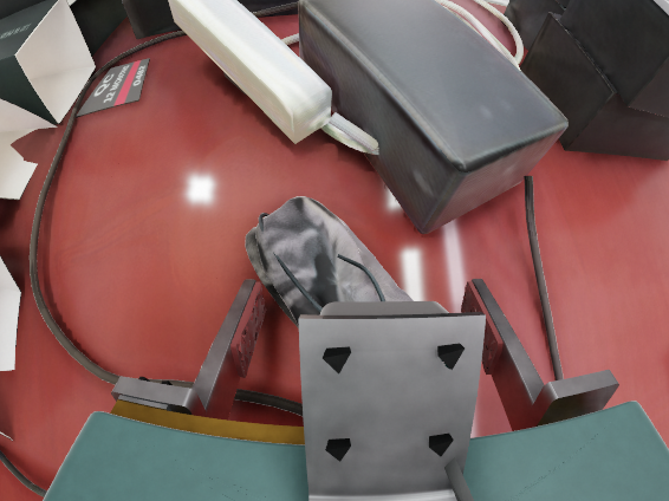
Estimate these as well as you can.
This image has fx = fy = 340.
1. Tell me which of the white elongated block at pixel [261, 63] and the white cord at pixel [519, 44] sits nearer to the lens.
white elongated block
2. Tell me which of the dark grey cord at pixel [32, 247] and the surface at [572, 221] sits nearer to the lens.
dark grey cord at pixel [32, 247]
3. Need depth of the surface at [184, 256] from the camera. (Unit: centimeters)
18.0
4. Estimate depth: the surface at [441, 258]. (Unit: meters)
0.185
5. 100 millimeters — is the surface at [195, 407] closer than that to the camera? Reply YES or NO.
YES
